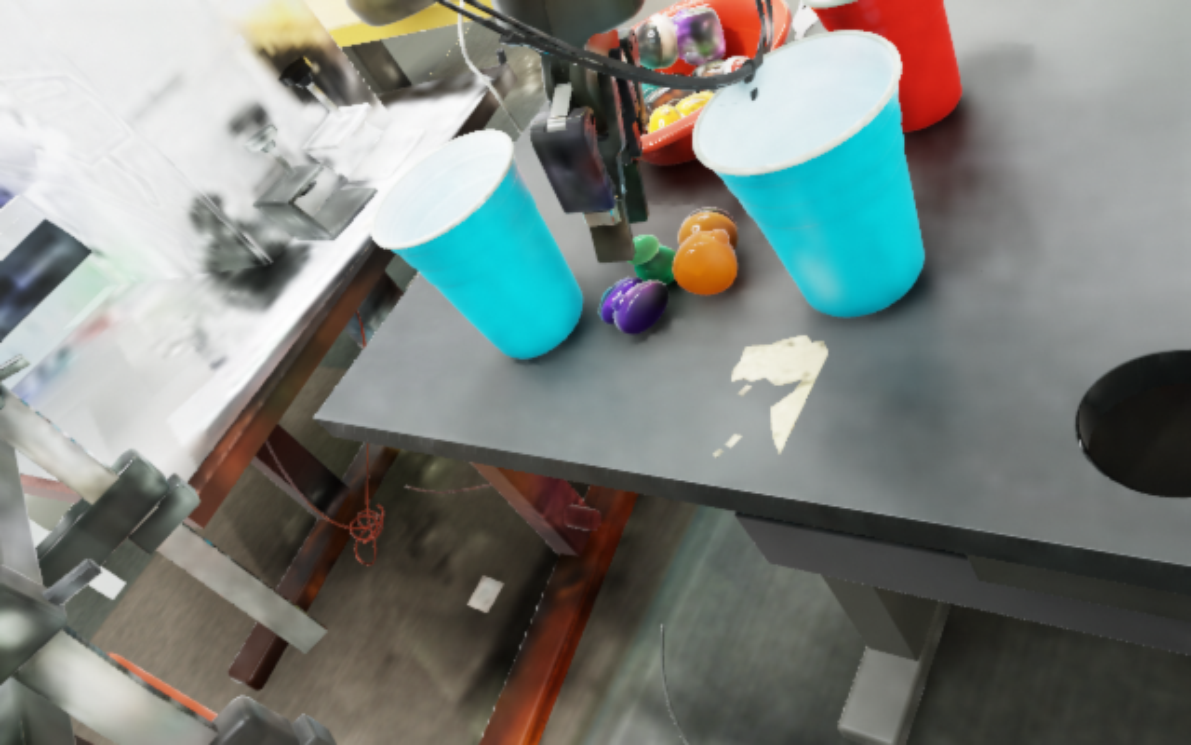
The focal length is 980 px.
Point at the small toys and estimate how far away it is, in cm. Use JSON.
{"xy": [680, 40], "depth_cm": 67.8}
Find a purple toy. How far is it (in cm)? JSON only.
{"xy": [639, 311], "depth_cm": 55.6}
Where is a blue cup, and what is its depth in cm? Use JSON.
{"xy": [808, 118], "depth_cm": 48.9}
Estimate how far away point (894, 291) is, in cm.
47.9
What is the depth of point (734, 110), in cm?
47.9
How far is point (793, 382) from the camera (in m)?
0.487
